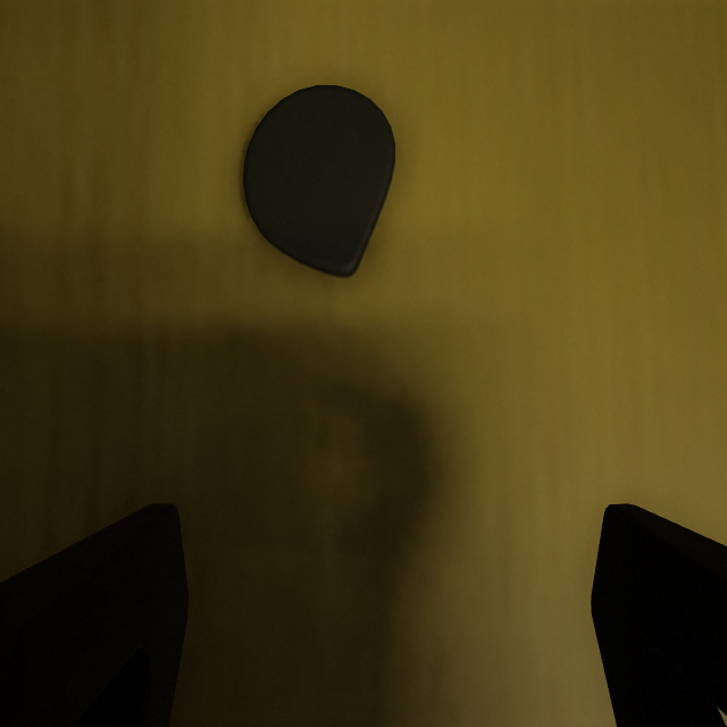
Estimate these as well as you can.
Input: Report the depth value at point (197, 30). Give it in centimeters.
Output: 12.3
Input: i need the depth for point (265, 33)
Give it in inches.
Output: 4.8
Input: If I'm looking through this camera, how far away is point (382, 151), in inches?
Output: 4.6
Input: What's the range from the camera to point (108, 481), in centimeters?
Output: 11.6
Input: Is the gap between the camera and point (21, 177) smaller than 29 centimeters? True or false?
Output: true
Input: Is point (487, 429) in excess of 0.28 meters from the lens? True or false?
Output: false
